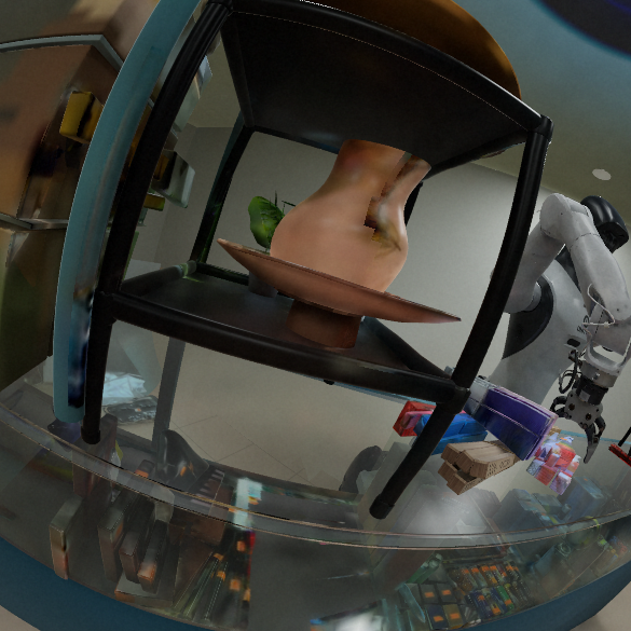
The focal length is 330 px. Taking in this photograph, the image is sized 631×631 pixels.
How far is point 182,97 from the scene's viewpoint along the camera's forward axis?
0.174 metres

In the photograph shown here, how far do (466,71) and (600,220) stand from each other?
85.2 cm

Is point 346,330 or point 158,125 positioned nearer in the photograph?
point 158,125

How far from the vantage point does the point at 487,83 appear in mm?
186

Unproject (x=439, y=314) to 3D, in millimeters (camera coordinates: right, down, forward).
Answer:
(87, -1, 217)

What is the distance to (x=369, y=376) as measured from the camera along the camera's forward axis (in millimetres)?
226

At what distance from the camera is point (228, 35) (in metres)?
0.198

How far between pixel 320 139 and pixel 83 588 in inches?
29.96

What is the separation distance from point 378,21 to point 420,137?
0.163 meters

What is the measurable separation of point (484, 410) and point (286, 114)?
523 mm

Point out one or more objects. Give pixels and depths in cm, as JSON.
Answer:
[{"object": "black rack", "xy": [357, 95], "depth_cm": 27.9}, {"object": "copper-brown round dish", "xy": [300, 278], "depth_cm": 21.8}]

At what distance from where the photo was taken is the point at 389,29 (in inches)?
6.67

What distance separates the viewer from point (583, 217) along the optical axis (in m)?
0.495

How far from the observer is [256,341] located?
0.211m

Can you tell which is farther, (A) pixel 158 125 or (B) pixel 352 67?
(B) pixel 352 67

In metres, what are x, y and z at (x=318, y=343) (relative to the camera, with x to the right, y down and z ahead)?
(0.003, 0.026, 0.304)

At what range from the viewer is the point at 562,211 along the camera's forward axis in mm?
530

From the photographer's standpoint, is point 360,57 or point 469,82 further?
point 360,57
